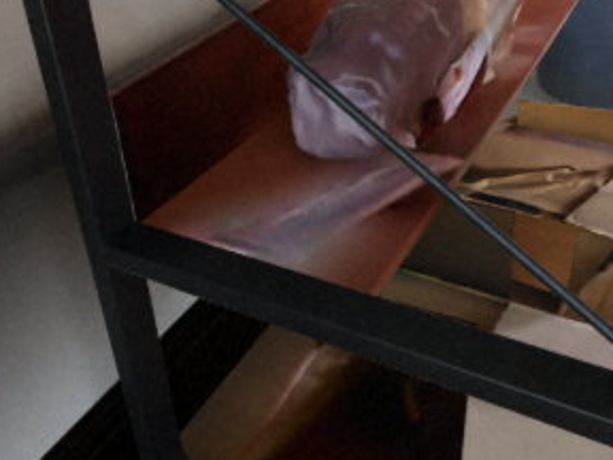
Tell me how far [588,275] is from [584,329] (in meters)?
0.232

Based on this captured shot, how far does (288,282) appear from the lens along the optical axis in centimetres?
35.6

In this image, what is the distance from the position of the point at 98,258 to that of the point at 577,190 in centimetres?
47.4

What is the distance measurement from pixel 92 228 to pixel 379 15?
0.769 ft

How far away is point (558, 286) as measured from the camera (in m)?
0.279

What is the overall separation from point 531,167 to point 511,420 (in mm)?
351

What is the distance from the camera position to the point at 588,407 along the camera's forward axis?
0.289 m

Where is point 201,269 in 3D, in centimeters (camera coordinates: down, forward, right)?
(2.0, 36.7, -5.6)

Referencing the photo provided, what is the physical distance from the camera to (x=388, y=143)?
27.9 cm

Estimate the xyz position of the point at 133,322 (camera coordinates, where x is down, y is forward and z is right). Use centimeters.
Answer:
(5.6, 43.2, -10.8)

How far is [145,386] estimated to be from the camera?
46.2cm

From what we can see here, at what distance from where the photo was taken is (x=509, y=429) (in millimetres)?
439

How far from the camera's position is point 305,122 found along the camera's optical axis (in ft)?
1.508

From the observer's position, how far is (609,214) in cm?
64.3

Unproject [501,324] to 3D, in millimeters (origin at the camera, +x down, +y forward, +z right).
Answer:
(57, 454, 117)

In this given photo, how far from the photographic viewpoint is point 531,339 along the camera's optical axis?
44.4 centimetres

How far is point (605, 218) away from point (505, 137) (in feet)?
0.546
